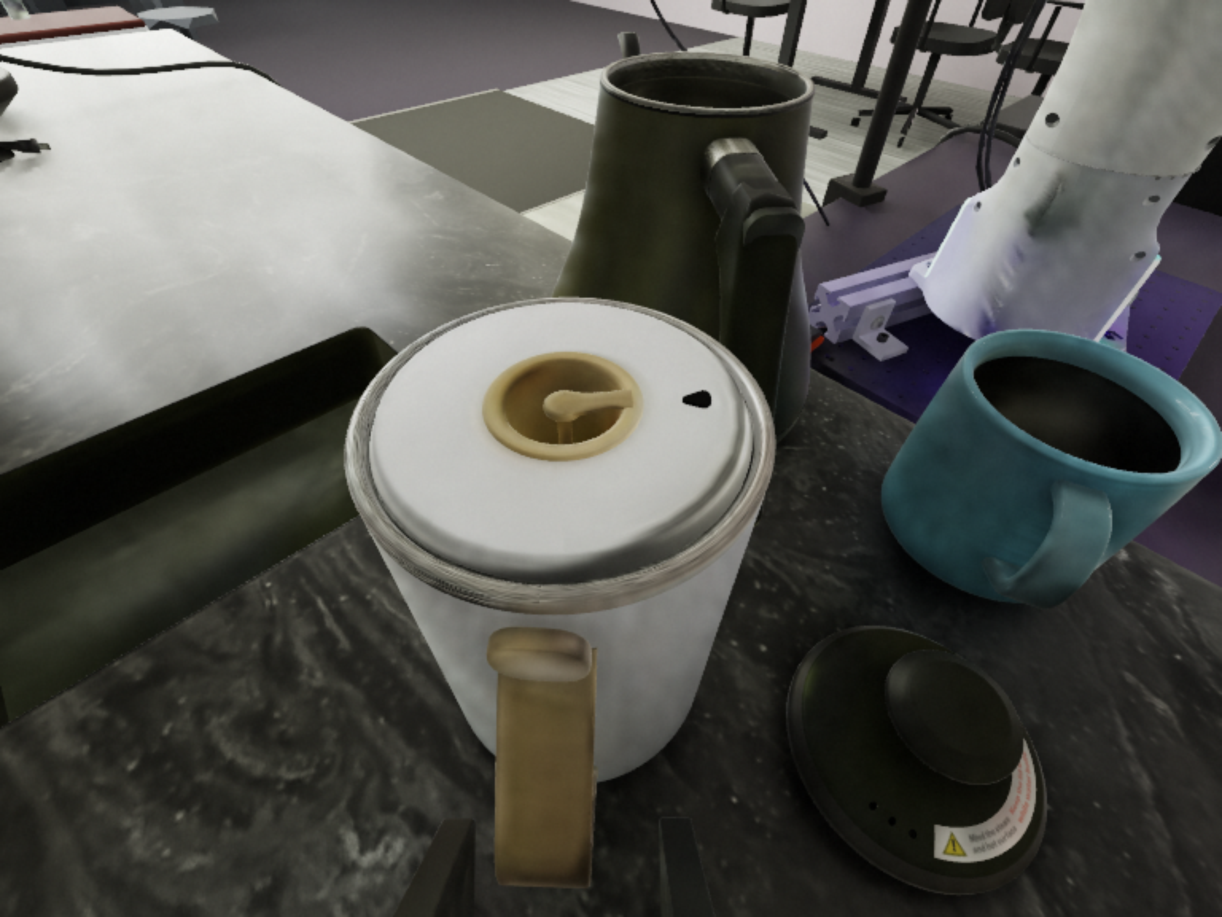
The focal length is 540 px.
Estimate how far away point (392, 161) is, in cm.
55.4
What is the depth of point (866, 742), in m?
0.177
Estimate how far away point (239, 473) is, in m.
0.448
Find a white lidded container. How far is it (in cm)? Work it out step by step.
Pixel: (619, 686)
Opposite edges: (426, 639), (758, 513)
Apparent size = sqrt((758 - 426)^2 + (639 - 513)^2) = 355 px
True size ≈ 7.5 cm
Distance = focal length * true size / apparent size = 540 * 7.5 / 355 = 11.4 cm
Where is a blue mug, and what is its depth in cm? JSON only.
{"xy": [1035, 421], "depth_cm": 24.3}
